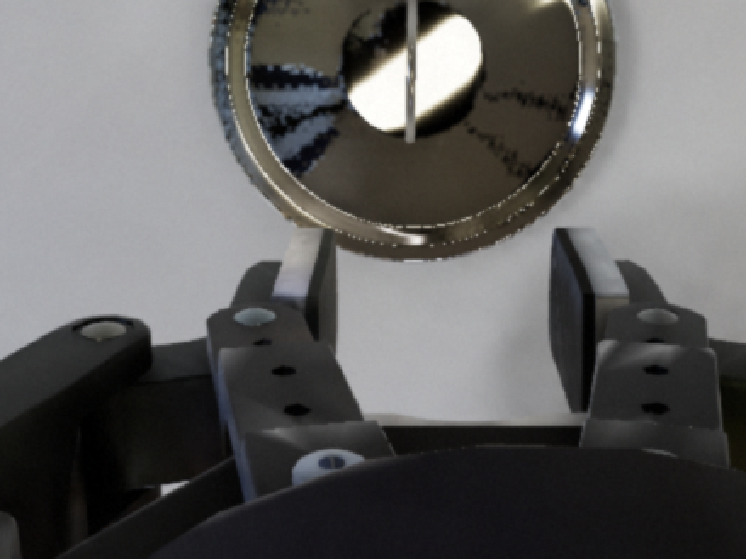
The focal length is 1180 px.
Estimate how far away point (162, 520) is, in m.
0.102
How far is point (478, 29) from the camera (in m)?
0.286
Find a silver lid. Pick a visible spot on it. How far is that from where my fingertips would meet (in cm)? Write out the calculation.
Where the fingertips would meet: at (444, 278), depth ≈ 19.6 cm
Silver lid: at (413, 36), depth ≈ 27.6 cm
Ahead = object depth − fingertip depth = 27.6 − 19.6 = 8.0 cm
Right of the fingertips ≈ -0.4 cm
Down from the fingertips ≈ -5.1 cm
Distance = √(ahead² + right² + down²) = √(8.0² + (-0.4)² + (-5.1)²) = 9.5 cm
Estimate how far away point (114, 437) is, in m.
0.140
